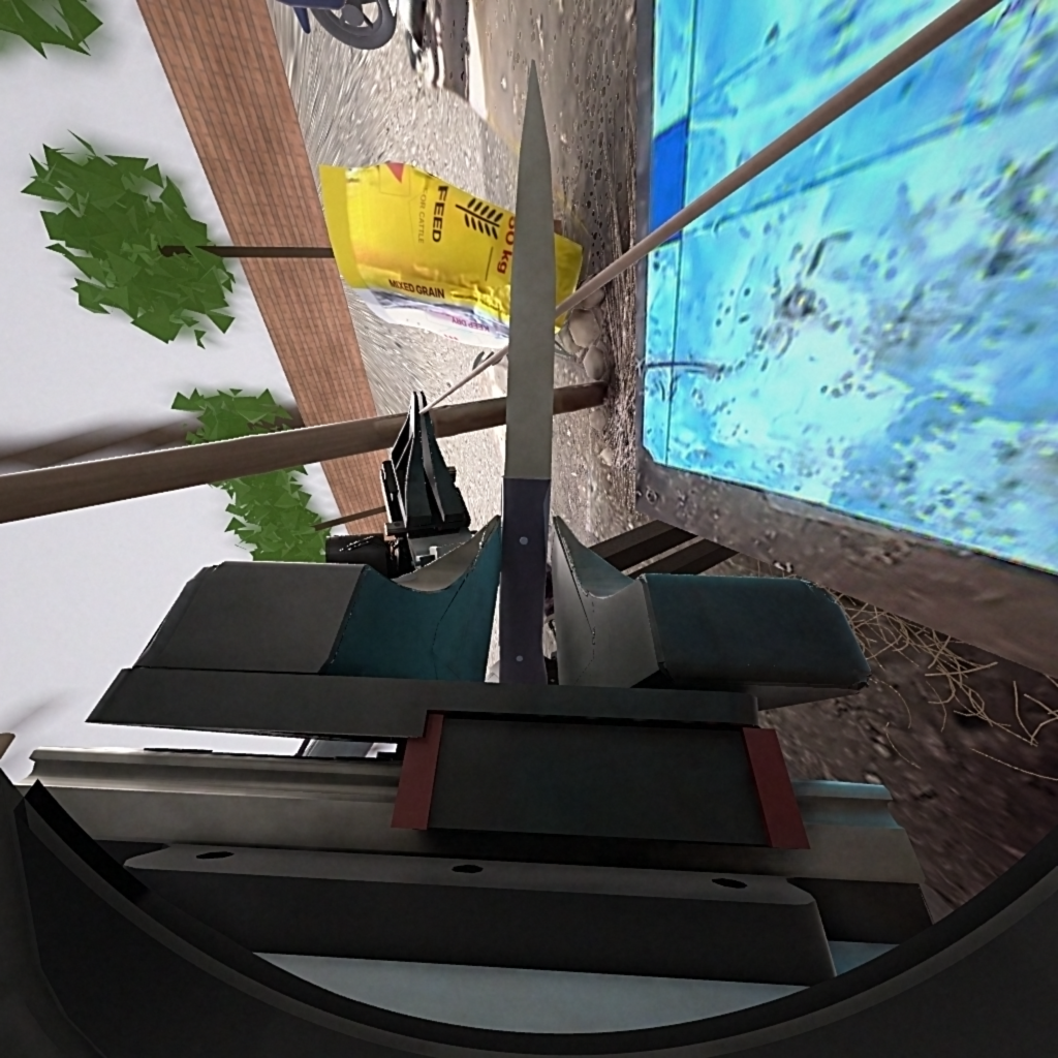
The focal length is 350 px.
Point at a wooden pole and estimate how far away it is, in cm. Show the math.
Position in the image: (249, 461)
Endpoints: (199, 444), (206, 483)
Apparent size = sqrt((206 - 199)^2 + (483 - 444)^2) = 40 px
True size ≈ 6.7 cm
Distance from the camera = focal length * true size / apparent size = 350 * 6.7 / 40 = 58.6 cm
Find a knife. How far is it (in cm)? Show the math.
Position in the image: (535, 285)
Endpoints: (507, 371), (553, 372)
Apparent size = sqrt((553 - 507)^2 + (372 - 371)^2) = 46 px
True size ≈ 1.7 cm
Distance from the camera = focal length * true size / apparent size = 350 * 1.7 / 46 = 12.9 cm
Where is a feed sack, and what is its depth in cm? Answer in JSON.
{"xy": [458, 239], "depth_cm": 84.3}
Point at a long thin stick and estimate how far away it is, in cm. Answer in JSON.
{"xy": [846, 99], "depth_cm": 5.6}
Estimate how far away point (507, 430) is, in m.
0.137
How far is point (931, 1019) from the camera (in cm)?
0.9
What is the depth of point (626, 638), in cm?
4.1
